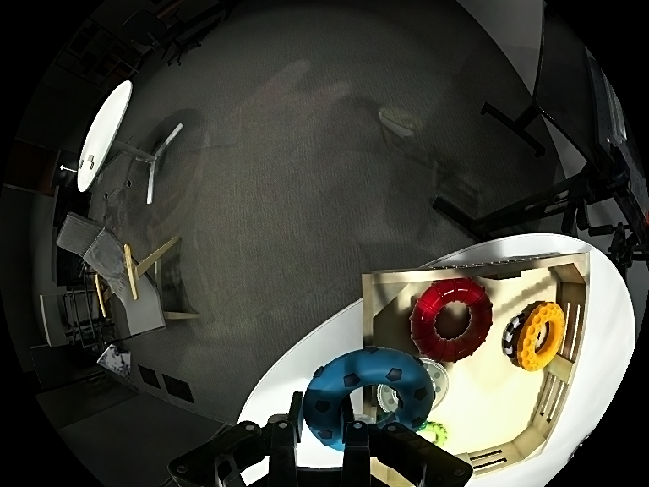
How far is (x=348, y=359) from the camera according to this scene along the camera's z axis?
0.423 ft

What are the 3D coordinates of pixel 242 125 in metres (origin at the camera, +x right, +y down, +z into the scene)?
(-0.653, -0.934, 1.539)

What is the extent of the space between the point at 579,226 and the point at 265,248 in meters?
1.454

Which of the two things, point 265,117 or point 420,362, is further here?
point 265,117

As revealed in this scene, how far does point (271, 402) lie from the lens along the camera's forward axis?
0.826 feet

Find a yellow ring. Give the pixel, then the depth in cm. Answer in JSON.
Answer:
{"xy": [537, 362], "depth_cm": 15.2}

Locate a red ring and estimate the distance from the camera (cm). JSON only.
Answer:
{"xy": [427, 306], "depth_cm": 19.4}

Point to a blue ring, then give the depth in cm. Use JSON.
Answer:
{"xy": [322, 408], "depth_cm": 11.8}

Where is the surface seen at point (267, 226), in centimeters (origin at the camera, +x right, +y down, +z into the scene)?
(-36.8, -11.2, 142.1)

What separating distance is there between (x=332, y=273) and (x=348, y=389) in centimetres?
119.3

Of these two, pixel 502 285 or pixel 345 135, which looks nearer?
pixel 502 285

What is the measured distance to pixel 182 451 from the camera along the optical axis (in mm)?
928

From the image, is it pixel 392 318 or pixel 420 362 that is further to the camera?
pixel 392 318

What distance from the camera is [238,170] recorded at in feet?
4.941

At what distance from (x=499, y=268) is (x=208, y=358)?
1927 mm

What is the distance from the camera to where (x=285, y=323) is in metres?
1.353

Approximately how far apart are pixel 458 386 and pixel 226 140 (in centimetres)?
193.5

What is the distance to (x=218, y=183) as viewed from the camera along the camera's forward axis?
154.0 cm

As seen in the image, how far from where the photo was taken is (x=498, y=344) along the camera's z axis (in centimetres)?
19.2

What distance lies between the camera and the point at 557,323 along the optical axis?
155 mm
